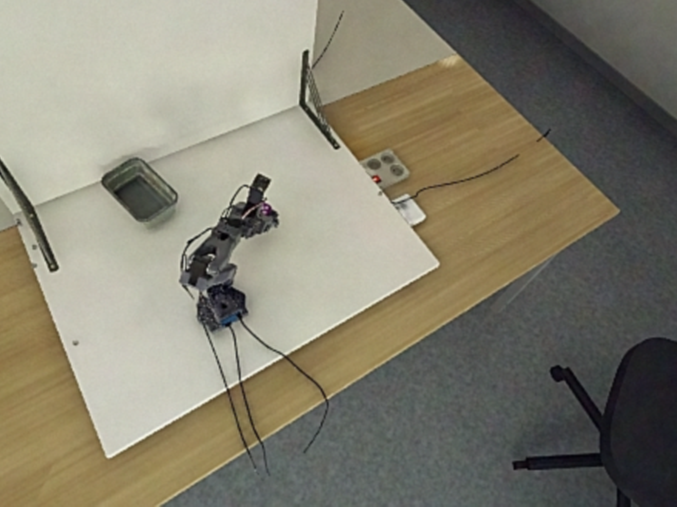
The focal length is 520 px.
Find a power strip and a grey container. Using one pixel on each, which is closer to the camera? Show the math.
Power strip: at (378, 164), depth ≈ 140.4 cm
Grey container: at (139, 182), depth ≈ 127.5 cm
Comparison: 127.5 < 140.4
Closer to the camera: grey container
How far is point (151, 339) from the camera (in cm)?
107.1
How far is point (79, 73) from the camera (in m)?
1.014
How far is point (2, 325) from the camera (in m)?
1.073
